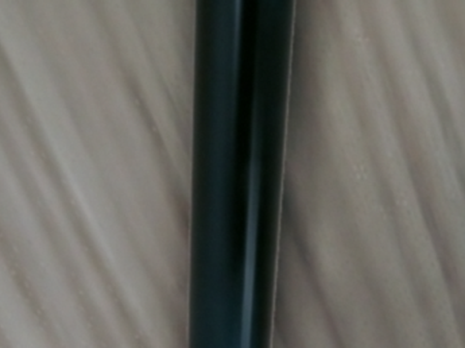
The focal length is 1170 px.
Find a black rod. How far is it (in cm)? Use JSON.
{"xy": [229, 235], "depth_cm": 14.1}
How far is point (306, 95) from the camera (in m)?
0.144
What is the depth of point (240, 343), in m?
0.149
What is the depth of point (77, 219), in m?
0.153
